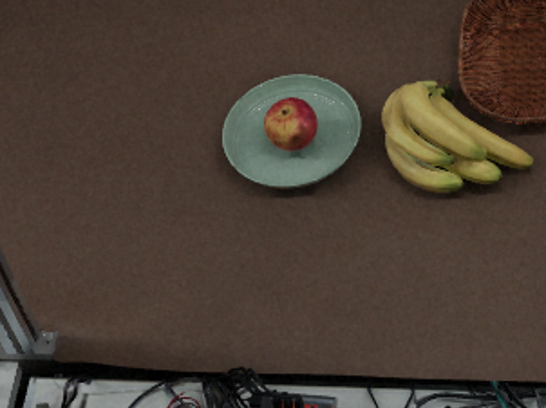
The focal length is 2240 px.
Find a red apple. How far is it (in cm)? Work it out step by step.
Location: (284, 116)
Edges: (272, 104), (309, 142)
Size in pixels = √((309 − 272)² + (142 − 104)²) = 53 px
True size ≈ 7.6 cm
Distance = focal length × true size ÷ size in pixels = 2240 × 7.6 ÷ 53 = 321.2 cm
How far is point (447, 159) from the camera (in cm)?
309.4
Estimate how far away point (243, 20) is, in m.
3.360
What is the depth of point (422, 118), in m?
3.099
